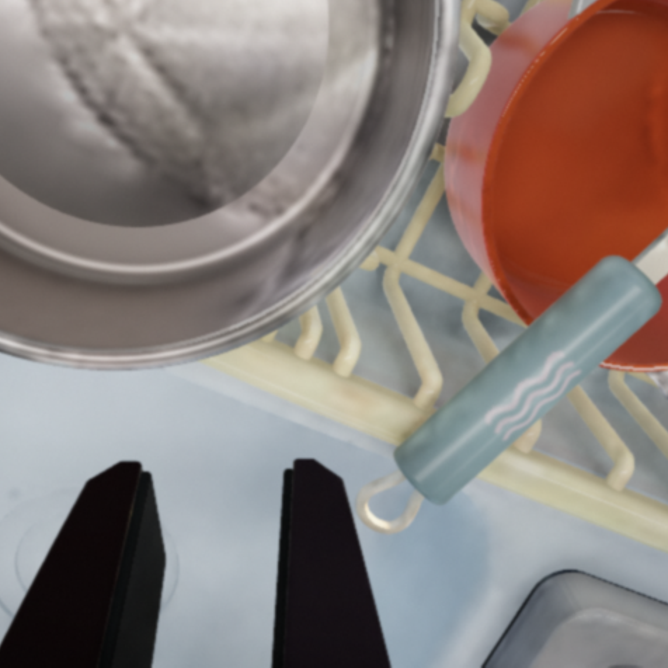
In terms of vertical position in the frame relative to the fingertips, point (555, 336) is further up.
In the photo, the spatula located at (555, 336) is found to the right of the gripper.
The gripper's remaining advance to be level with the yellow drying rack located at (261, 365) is 37 mm.
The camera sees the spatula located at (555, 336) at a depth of 154 mm.
